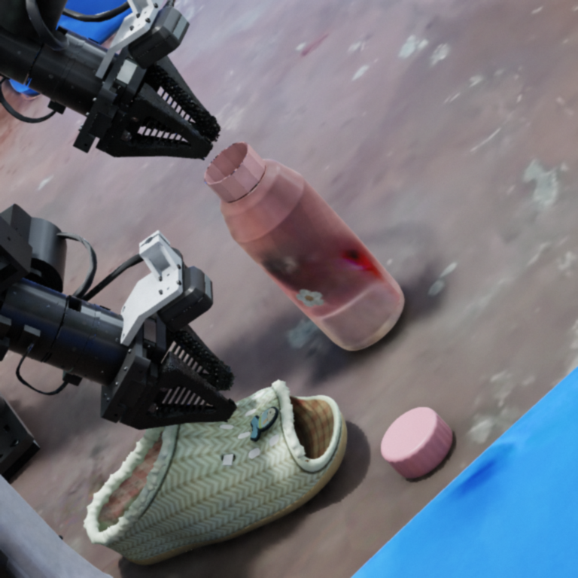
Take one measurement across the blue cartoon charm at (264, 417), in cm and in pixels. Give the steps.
Actual size ≈ 2.9 cm
Edge pixels: (251, 433), (275, 407)
Apparent size = √((275 − 251)² + (433 − 407)²) = 35 px
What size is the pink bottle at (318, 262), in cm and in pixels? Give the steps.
Actual size ≈ 20.9 cm
Edge pixels: (219, 153), (384, 335)
Apparent size = √((384 − 219)² + (335 − 153)²) = 246 px
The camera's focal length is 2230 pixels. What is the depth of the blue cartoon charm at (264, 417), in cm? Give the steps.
Depth = focal length × actual size ÷ apparent size = 2230 × 2.9 ÷ 35 = 184.8 cm
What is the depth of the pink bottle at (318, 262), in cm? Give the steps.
Depth = focal length × actual size ÷ apparent size = 2230 × 20.9 ÷ 246 = 189.5 cm
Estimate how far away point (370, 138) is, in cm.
215.9
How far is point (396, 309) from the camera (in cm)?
189.8
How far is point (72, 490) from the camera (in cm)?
206.7
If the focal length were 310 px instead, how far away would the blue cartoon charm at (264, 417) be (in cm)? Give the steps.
Depth = focal length × actual size ÷ apparent size = 310 × 2.9 ÷ 35 = 25.7 cm
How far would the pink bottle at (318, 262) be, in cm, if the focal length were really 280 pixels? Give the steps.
Depth = focal length × actual size ÷ apparent size = 280 × 20.9 ÷ 246 = 23.8 cm
